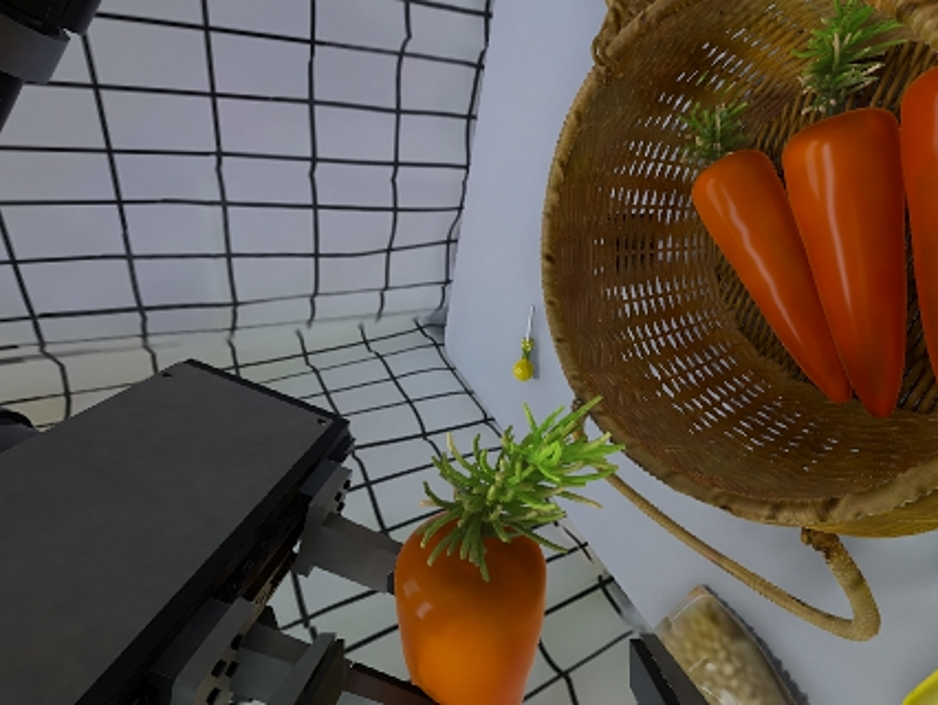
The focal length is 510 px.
Measured only along the gripper's pointing direction, how far away from the fingertips is the orange carrot located at (450,617), in inches? Around 0.2 inches forward.
Measured only along the gripper's pointing direction, how far away from the fingertips is the point at (223,560), in inches? Around 0.9 inches forward.
Measured only along the gripper's pointing direction, how far away from the fingertips is the point at (137,582), in inches? Around 0.3 inches forward.
